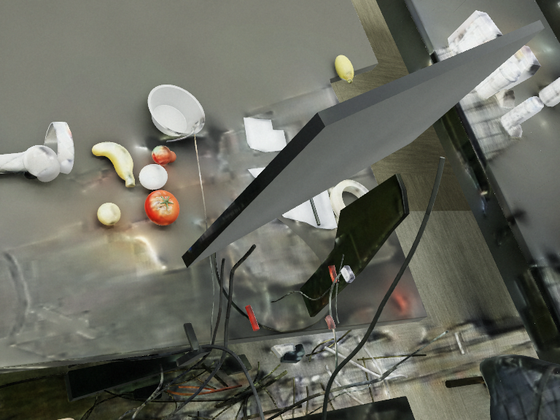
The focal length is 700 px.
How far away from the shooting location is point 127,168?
1192mm

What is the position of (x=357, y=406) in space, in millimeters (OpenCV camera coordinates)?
(138, 348, 1241)

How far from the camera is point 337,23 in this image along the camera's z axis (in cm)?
181.3

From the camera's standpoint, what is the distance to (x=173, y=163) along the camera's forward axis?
50.67 inches

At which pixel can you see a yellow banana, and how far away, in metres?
[112,151], 1.196 metres

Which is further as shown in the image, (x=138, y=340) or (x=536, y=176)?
(x=536, y=176)

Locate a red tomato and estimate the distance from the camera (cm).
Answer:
(158, 210), 116.6 cm

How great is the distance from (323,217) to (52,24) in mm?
636

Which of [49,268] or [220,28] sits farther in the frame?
[220,28]

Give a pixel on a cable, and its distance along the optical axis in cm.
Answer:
(372,324), 90.6 cm

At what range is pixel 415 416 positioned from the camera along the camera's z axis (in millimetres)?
1995

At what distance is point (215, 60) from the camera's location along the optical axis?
4.891ft

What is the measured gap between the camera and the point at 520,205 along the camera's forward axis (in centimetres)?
183.6

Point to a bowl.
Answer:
[174,118]

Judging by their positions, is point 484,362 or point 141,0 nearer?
point 141,0

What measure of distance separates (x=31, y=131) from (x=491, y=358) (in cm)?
107.7

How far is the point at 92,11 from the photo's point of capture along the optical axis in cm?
137.3

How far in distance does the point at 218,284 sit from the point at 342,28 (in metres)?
0.893

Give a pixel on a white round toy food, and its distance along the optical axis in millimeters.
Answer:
(151, 180), 1195 millimeters

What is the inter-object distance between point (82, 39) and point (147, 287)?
1.684 ft

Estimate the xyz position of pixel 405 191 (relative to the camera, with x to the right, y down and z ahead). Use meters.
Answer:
(0.194, -0.029, 1.081)

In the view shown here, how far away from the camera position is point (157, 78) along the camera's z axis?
1374 mm

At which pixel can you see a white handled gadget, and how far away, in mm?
(44, 168), 1071 mm
